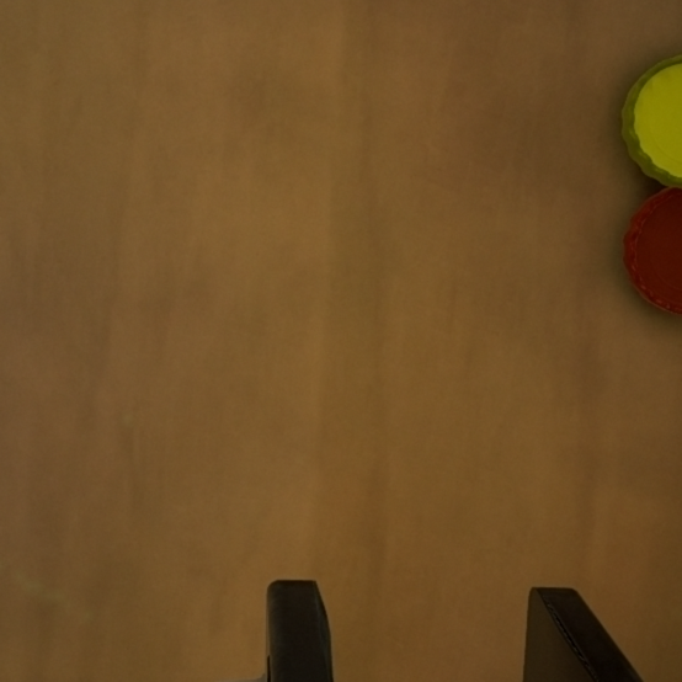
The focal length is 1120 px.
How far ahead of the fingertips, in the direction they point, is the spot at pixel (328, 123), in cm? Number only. 11.3
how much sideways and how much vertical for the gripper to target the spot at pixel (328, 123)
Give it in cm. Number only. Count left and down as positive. (+0.6, -7.7)
